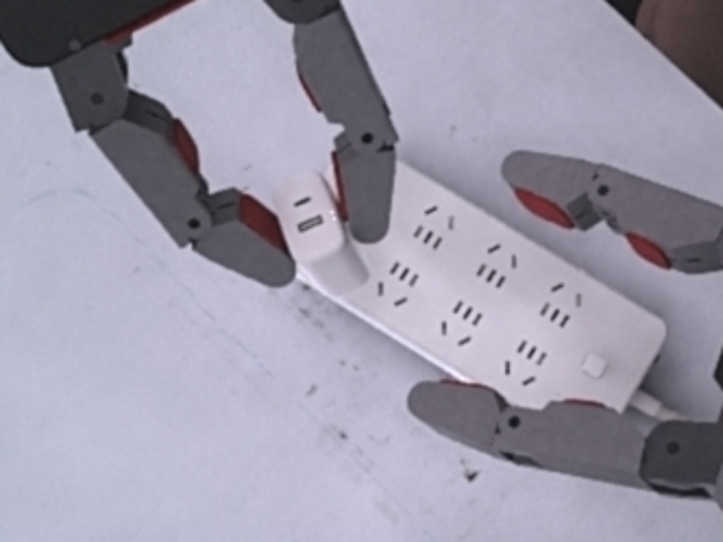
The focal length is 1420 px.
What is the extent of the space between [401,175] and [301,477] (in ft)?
0.592

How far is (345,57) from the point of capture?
2.101ft

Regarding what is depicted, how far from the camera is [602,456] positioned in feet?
2.093

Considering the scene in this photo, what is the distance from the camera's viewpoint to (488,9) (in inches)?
33.68

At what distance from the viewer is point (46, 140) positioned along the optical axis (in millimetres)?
850

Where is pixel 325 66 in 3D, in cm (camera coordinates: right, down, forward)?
(-1.6, -9.3, 64.1)

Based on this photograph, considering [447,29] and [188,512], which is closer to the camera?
[188,512]

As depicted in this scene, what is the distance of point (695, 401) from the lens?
803 mm

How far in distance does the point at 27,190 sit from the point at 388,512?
0.932ft

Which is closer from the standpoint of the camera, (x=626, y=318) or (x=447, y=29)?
(x=626, y=318)

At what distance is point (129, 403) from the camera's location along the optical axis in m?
0.816

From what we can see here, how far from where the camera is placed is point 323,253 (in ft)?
2.238

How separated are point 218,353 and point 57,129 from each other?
0.167m

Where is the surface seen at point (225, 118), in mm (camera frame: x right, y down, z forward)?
(-81, -91, 848)

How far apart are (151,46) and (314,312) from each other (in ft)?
0.627

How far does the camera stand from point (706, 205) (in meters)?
0.661
